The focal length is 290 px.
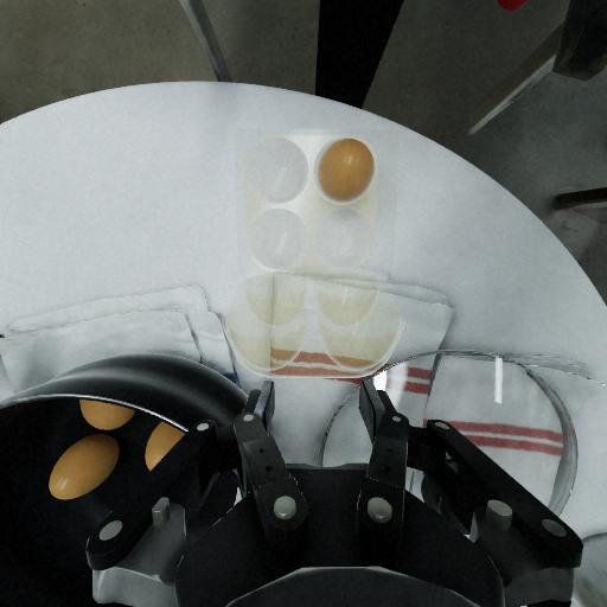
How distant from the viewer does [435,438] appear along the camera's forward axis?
0.12 m

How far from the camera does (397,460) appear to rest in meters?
0.10

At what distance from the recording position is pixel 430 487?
253 mm

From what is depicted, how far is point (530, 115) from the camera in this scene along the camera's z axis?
87.1 cm

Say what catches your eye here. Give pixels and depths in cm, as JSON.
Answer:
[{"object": "white towel", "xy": [572, 383], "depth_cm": 26.2}, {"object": "egg", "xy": [344, 185], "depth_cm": 20.0}]

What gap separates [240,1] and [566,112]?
1.00 meters

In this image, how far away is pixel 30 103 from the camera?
0.86 metres

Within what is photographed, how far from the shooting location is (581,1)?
0.410ft

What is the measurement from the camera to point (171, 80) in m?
0.85

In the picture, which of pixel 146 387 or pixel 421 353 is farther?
pixel 421 353

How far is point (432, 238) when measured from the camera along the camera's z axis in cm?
25.6

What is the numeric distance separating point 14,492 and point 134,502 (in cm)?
28.2

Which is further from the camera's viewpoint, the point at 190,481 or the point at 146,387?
the point at 146,387

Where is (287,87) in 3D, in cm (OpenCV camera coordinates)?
(-4.7, -63.7, 85.7)

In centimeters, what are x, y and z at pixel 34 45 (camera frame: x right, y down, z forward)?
(-77.2, -74.2, 83.8)

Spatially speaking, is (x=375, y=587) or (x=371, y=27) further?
(x=371, y=27)

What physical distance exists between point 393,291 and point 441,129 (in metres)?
0.87

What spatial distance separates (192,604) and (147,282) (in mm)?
245
